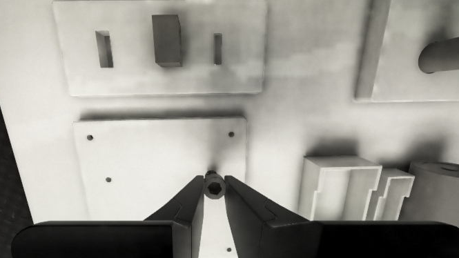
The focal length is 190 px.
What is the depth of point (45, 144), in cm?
12.6
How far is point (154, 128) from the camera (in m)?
0.117
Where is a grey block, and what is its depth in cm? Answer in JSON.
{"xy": [172, 41], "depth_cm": 9.0}
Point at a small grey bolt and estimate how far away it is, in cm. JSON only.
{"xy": [215, 179], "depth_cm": 10.0}
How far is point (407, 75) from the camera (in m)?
0.108
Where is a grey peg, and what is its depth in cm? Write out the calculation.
Pixel: (444, 57)
Opposite edges: (442, 40), (445, 70)
Apparent size = sqrt((445 - 442)^2 + (70 - 40)^2) = 30 px
Actual size: about 1.6 cm
Depth = focal length * actual size / apparent size = 190 * 1.6 / 30 = 10.1 cm
